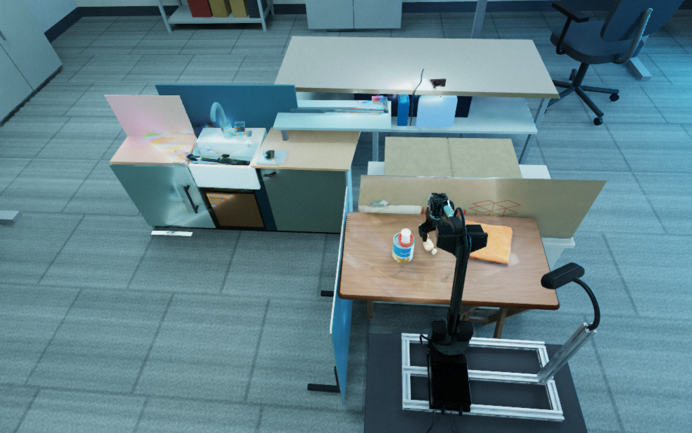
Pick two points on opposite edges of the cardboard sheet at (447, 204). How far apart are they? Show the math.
Actual span ≈ 75.7 cm
Edges: (358, 203), (589, 208)
Span in the image = sqrt((589 - 358)^2 + (208 - 203)^2) = 231 px
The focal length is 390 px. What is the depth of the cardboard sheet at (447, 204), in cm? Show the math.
Depth = focal length * actual span / span in the image = 390 * 75.7 / 231 = 127.8 cm
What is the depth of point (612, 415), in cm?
155.8
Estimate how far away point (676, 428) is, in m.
1.519
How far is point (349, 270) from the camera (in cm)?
122.8
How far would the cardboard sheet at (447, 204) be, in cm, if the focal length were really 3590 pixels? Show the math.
Depth = focal length * actual span / span in the image = 3590 * 75.7 / 231 = 1176.5 cm
